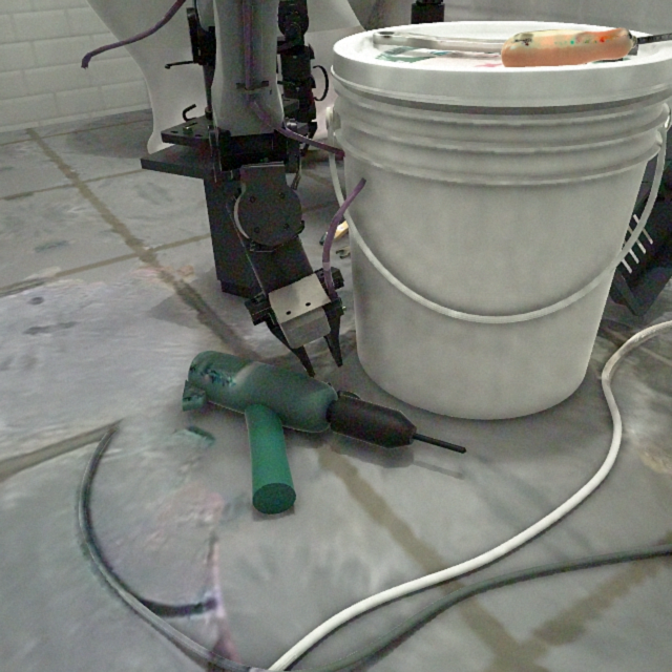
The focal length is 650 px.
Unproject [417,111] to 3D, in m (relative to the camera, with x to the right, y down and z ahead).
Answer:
(0.064, -0.176, 0.507)

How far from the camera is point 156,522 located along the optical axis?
0.564 m

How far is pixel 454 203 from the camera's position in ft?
1.759

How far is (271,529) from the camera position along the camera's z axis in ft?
1.817

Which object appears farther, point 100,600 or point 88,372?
point 88,372

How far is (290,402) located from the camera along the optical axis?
62.7cm

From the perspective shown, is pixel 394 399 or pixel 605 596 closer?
pixel 605 596

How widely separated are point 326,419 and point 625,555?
0.283 m

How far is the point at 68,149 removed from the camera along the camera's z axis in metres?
1.518

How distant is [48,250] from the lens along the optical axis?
3.432 ft

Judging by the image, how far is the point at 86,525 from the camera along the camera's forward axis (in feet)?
1.825

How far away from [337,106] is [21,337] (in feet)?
1.657

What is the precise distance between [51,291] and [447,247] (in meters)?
0.624

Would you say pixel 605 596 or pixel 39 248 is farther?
pixel 39 248

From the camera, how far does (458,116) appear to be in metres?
0.493

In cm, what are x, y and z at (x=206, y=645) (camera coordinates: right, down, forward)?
(-9.4, 22.3, 46.7)

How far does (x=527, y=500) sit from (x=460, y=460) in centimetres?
7.3

